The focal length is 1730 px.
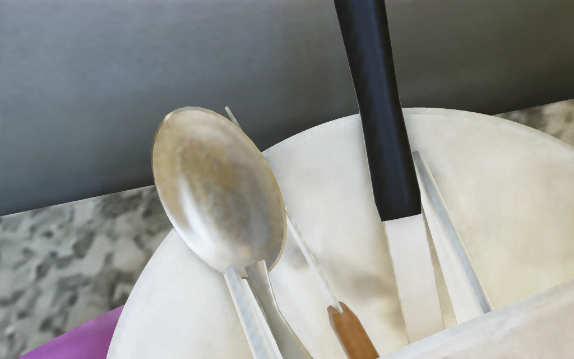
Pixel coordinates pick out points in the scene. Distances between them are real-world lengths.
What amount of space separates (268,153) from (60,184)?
219mm

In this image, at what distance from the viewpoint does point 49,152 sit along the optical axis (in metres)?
0.769

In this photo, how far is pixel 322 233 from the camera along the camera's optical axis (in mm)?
611

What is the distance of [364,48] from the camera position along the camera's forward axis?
0.577 m

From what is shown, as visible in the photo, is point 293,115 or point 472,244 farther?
point 293,115

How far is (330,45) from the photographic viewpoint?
2.374 ft

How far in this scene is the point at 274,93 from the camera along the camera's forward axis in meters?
0.744

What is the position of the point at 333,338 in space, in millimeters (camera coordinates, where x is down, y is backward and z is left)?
(59, -638, -17)

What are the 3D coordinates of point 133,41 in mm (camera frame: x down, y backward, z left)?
(-58, -721, 64)

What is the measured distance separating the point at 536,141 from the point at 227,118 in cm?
19.6

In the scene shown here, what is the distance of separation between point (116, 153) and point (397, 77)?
5.17 inches

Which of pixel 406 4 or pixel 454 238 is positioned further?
pixel 406 4

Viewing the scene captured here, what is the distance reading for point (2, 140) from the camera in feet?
2.504

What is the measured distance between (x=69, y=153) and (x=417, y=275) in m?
0.234

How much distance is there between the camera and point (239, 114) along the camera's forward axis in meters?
0.753

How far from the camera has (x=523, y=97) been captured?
0.747 meters

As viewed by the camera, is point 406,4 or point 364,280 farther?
point 406,4

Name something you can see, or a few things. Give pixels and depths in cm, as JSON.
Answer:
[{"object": "silver spoon", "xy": [207, 147], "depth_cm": 58.1}, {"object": "brown handled utensil", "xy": [360, 345], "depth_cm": 58.8}, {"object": "black handled knife", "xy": [379, 138], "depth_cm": 58.0}]
